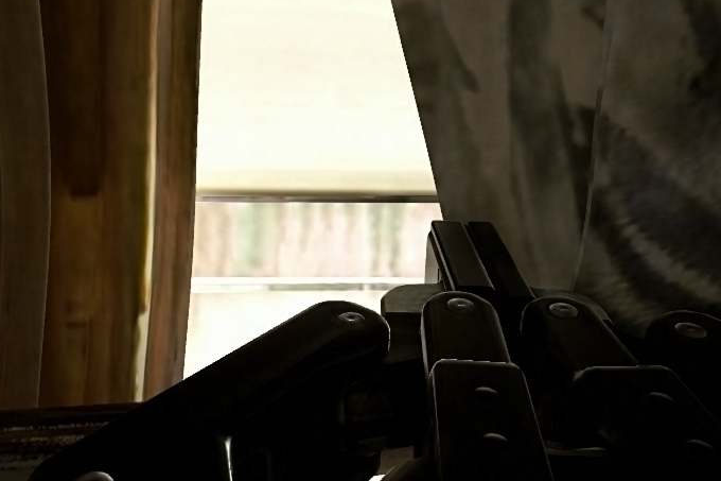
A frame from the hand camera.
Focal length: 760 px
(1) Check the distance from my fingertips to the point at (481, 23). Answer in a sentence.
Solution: The Euclidean distance from the gripper fingertips to the point at (481, 23) is 6.2 cm.
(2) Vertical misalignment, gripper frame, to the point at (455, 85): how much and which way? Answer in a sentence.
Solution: In the gripper's frame, the point at (455, 85) sits relative to its pointing line, up or down, at 3.3 cm up.
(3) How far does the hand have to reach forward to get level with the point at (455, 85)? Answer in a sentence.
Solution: Along the tool axis, the point at (455, 85) sits beyond the tool tip by 3.2 cm.
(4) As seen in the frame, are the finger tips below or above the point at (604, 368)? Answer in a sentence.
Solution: The finger tips appear above the point at (604, 368) in the frame.
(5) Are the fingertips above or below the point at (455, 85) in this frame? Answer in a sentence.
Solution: The fingertips appear below the point at (455, 85) in the frame.
